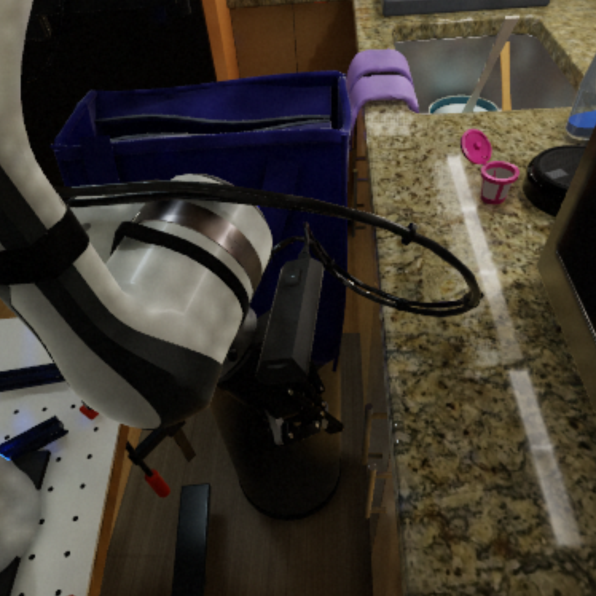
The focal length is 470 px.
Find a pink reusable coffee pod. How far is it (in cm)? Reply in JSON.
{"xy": [472, 142], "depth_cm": 66.4}
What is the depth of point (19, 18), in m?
0.176
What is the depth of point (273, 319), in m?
0.410
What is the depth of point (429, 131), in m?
0.824
